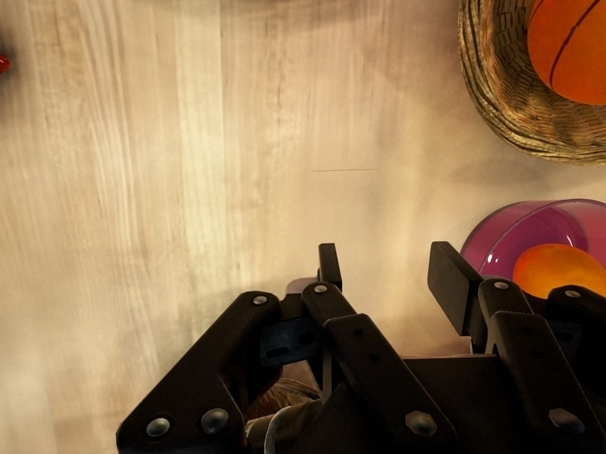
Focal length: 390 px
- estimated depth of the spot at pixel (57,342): 27.5 cm
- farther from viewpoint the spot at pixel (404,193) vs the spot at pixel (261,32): the spot at pixel (404,193)
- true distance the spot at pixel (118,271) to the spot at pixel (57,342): 7.0 cm
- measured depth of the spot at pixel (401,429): 6.8 cm
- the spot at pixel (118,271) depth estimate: 26.6 cm
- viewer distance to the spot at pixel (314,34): 23.9 cm
